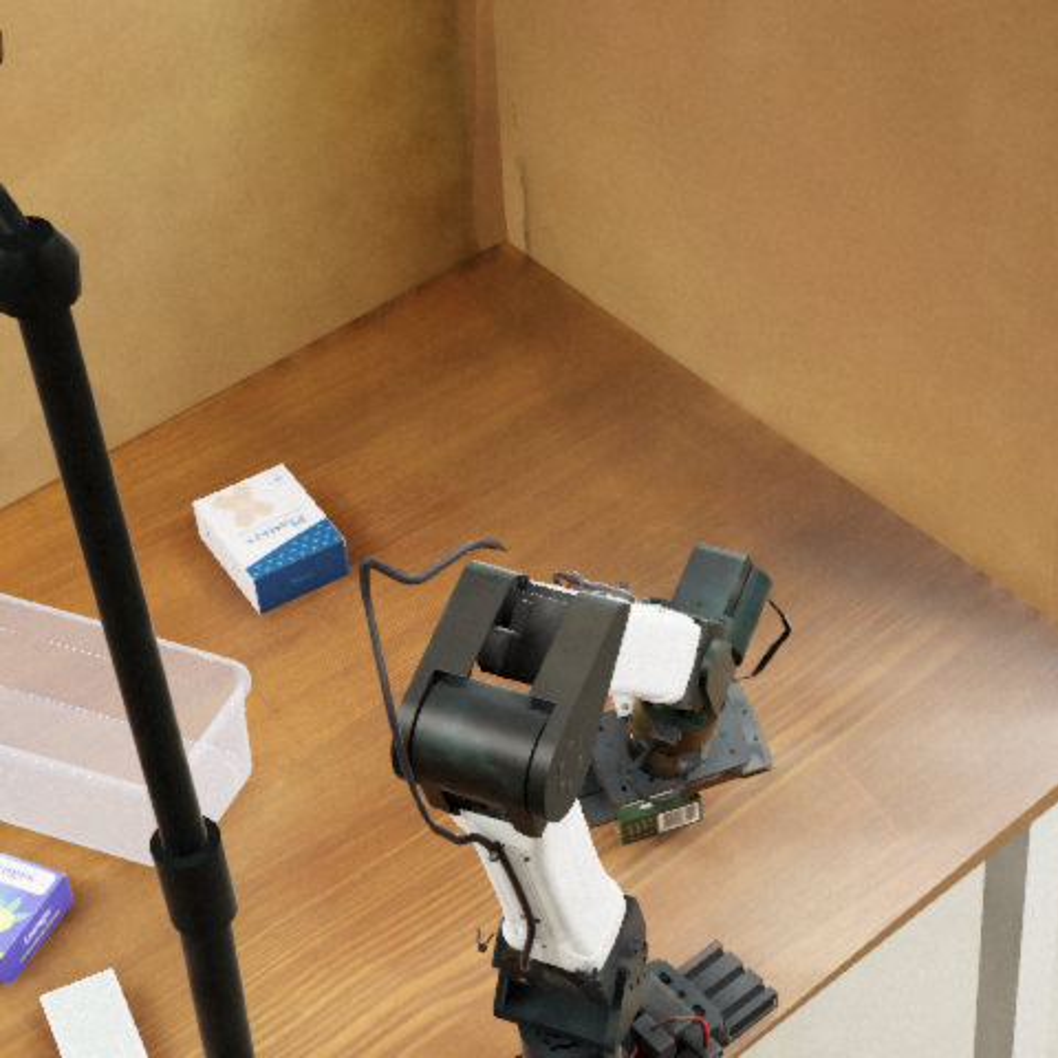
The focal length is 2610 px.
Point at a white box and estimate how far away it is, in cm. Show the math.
Pixel: (106, 1023)
Edges: (57, 1040), (129, 1012)
Apparent size = sqrt((129 - 57)**2 + (1040 - 1012)**2) = 77 px
Real size ~ 4.8 cm
Distance from the camera = focal length * real size / apparent size = 2610 * 4.8 / 77 = 162.7 cm
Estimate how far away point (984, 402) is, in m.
1.943
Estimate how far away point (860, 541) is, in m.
2.085
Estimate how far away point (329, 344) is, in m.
2.262
